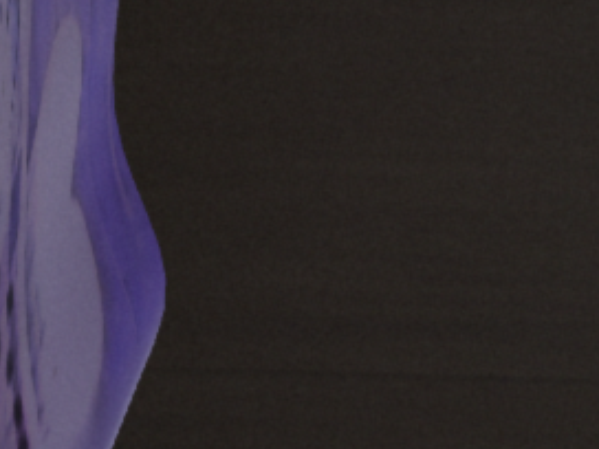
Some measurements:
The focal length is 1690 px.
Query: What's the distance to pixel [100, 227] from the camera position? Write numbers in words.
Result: forty-three centimetres
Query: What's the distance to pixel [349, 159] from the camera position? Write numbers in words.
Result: eighty centimetres
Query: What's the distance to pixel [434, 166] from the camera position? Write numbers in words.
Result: eighty centimetres
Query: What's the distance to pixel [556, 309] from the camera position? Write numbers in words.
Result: eighty-three centimetres
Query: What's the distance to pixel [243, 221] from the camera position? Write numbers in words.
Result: eighty-one centimetres
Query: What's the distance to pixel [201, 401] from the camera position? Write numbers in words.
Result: eighty-four centimetres
